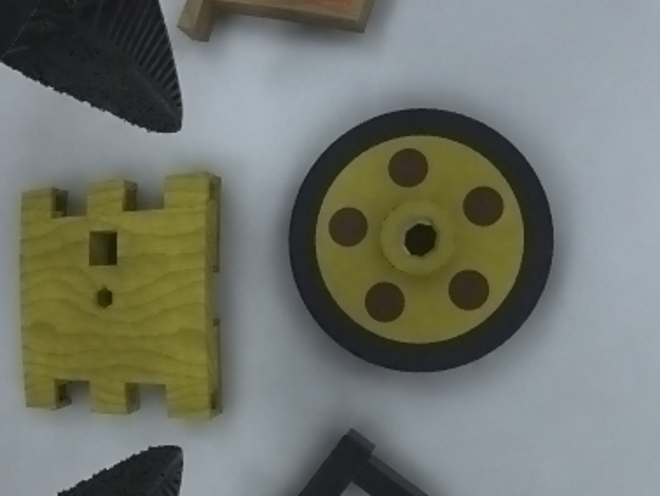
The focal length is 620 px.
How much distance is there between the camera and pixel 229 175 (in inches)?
8.25

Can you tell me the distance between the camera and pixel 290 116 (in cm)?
20.6

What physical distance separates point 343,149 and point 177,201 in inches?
2.25

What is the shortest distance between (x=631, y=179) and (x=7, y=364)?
0.24m

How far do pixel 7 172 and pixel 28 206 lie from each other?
32 mm

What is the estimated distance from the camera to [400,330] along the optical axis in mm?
180

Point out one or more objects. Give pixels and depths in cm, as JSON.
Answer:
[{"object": "board", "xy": [79, 316], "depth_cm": 20.7}, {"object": "wheel", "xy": [351, 243], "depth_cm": 18.5}]

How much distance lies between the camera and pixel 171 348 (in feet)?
0.65

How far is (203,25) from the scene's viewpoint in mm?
207

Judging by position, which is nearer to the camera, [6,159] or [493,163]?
[493,163]

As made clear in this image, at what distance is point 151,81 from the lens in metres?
0.15

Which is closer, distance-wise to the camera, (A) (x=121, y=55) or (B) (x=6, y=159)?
(A) (x=121, y=55)

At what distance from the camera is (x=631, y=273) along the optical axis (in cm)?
17.7

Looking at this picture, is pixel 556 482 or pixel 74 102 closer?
pixel 556 482

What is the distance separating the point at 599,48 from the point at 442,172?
7.0 cm

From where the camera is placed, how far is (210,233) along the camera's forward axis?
201 mm

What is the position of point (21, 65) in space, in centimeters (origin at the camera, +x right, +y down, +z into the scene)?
(-7.3, -4.4, 13.0)

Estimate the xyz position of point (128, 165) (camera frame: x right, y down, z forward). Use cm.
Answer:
(-7.4, -3.2, 22.0)
